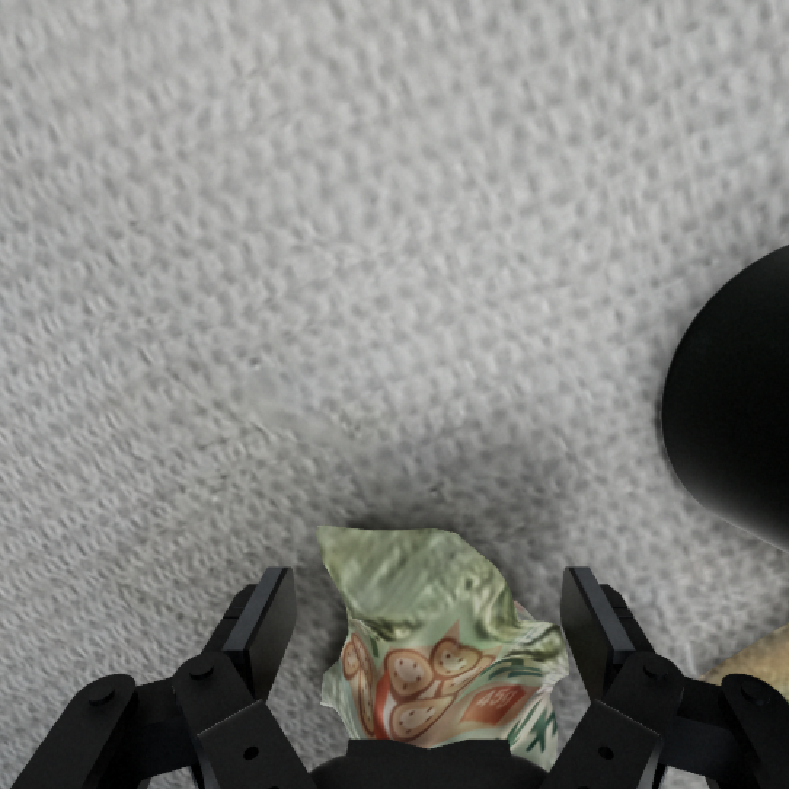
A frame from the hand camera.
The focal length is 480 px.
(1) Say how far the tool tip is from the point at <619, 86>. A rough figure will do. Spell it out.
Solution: Fifteen centimetres.
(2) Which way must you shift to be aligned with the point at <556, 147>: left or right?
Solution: Right.
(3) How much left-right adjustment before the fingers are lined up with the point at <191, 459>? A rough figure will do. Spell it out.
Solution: Eight centimetres to the left.
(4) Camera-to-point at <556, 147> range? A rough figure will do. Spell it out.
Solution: Thirteen centimetres.
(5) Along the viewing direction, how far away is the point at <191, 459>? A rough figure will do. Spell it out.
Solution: Sixteen centimetres.
